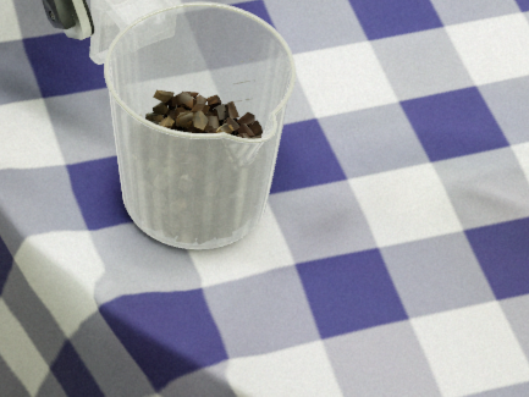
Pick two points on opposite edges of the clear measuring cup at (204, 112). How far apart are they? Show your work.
True size ~ 11.0 cm
Edges: (179, 3), (235, 241)
Size in pixels = sqrt((235 - 179)**2 + (241 - 3)**2) = 244 px
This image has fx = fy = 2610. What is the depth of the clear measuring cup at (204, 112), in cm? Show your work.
Distance from the camera = focal length * true size / size in pixels = 2610 * 11.0 / 244 = 117.7 cm
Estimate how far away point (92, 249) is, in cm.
117.6
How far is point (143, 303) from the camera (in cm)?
115.2
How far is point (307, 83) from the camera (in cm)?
126.0
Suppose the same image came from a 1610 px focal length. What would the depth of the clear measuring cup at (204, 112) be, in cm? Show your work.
Distance from the camera = focal length * true size / size in pixels = 1610 * 11.0 / 244 = 72.6 cm
